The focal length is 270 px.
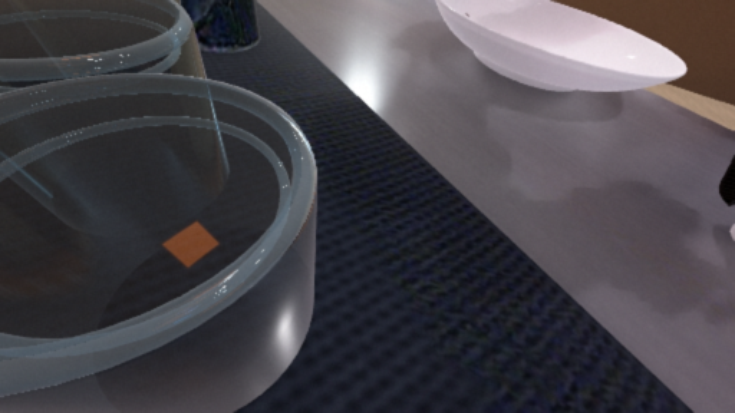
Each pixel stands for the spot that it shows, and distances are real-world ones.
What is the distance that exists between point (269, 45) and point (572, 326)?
0.343 metres

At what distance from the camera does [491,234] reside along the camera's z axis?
16.4 centimetres

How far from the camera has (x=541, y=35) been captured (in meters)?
0.446

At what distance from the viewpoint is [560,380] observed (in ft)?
0.382

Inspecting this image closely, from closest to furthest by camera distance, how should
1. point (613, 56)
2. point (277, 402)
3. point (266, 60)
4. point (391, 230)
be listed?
point (277, 402) < point (391, 230) < point (266, 60) < point (613, 56)

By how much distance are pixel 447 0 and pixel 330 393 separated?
1.602 feet

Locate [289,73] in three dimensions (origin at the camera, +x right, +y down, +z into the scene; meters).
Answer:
(-0.073, -0.123, 0.253)

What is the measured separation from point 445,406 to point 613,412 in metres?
0.072

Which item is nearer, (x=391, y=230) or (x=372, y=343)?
(x=372, y=343)

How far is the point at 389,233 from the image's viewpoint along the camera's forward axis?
0.152 metres

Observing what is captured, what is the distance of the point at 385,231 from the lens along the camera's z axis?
0.153 metres

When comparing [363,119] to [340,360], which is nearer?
[340,360]

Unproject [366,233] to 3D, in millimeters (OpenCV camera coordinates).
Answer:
(0, 15, 150)

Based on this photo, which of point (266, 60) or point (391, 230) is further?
point (266, 60)

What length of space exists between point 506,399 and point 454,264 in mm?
60

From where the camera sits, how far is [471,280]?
0.463ft

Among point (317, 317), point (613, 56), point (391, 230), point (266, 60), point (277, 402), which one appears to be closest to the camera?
point (277, 402)

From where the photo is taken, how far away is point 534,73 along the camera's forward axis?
292 mm

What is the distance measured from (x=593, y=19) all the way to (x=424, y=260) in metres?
0.545

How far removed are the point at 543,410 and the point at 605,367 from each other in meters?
0.041

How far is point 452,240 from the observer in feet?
0.513

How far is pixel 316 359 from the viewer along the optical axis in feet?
0.350

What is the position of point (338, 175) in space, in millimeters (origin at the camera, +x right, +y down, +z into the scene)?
(-19, -20, 175)
